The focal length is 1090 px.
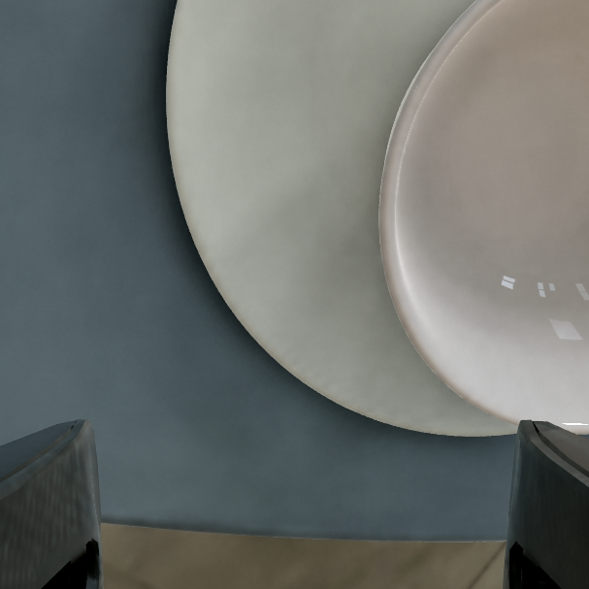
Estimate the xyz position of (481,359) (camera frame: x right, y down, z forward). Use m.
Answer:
(0.044, 0.015, 0.256)

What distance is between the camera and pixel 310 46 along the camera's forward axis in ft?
0.857

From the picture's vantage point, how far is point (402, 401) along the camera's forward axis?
28.6cm

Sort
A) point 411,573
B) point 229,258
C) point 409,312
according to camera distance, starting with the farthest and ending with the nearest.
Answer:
1. point 411,573
2. point 229,258
3. point 409,312

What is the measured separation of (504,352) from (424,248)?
0.032m

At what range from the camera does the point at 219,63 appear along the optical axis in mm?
248

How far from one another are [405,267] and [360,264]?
0.125 feet

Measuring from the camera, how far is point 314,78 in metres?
0.265

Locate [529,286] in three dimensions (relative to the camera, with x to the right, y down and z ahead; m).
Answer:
(0.061, -0.002, 0.282)

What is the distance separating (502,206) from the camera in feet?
0.922

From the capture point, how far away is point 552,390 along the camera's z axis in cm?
25.8

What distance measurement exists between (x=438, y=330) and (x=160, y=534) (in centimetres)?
96.0

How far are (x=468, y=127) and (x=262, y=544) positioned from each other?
981 millimetres

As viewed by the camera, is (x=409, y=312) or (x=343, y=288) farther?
(x=343, y=288)

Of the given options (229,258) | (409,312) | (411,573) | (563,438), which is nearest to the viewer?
(563,438)

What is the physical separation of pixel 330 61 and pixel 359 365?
0.253 ft

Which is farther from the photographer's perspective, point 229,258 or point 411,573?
point 411,573

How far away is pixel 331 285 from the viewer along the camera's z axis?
0.277m

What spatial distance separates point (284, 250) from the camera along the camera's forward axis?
26.9 centimetres

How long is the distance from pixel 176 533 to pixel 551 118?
955mm

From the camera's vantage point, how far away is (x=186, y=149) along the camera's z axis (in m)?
0.248

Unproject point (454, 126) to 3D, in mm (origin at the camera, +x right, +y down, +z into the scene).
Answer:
(40, -41, 269)
